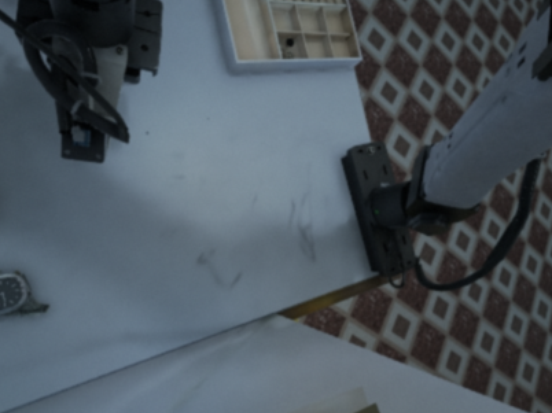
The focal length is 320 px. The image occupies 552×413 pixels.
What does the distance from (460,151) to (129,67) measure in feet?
0.94

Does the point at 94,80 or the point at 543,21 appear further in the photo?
the point at 94,80

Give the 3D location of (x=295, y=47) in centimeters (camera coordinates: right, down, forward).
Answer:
(2.8, -23.4, 49.1)

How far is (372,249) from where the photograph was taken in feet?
1.59

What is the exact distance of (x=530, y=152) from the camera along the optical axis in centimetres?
25.0

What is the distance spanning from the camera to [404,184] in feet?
1.43

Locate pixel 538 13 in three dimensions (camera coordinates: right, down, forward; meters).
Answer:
(0.148, -0.109, 0.198)

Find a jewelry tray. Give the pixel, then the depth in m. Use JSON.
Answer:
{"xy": [260, 39], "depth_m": 0.465}

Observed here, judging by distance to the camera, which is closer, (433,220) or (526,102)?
(526,102)

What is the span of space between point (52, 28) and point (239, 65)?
242 millimetres

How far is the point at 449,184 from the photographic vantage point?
1.053 feet

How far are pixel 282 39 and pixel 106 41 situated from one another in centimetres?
30.0

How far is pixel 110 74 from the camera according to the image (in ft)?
0.83

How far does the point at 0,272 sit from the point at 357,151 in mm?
454

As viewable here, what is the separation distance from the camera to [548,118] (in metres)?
0.21

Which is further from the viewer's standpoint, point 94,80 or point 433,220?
point 433,220

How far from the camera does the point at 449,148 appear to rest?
299mm

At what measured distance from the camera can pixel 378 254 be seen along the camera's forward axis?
477 millimetres
